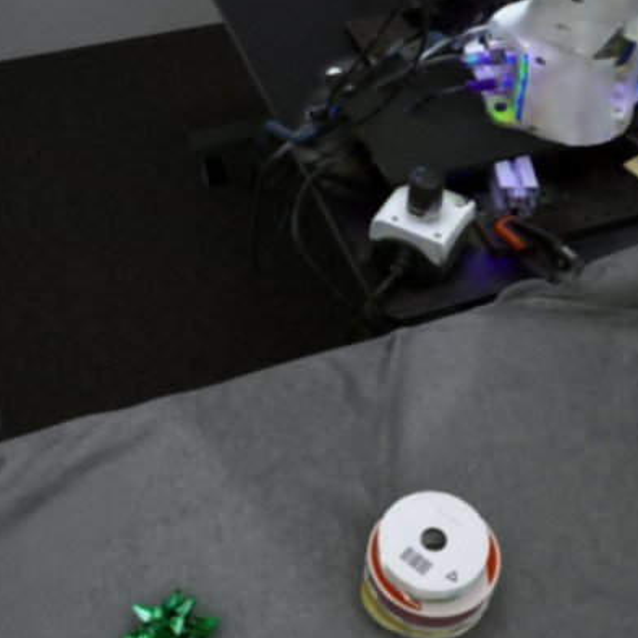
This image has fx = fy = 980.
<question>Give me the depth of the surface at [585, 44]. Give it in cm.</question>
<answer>Roughly 97.1 cm from the viewpoint.</answer>
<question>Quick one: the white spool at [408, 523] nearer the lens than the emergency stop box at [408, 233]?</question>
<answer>Yes.</answer>
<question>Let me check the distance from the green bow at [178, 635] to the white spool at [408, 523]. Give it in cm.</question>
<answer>They're about 19.1 cm apart.</answer>
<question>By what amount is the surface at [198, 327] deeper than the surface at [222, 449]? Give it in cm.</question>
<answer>105.7 cm.</answer>
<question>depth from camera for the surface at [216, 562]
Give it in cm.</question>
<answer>Depth: 78.5 cm.</answer>
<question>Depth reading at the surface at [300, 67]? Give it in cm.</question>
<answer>Estimated at 124.9 cm.</answer>
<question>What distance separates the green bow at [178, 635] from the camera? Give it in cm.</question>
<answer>It's about 73.7 cm away.</answer>
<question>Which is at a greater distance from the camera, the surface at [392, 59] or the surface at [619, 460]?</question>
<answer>Probably the surface at [392, 59].</answer>
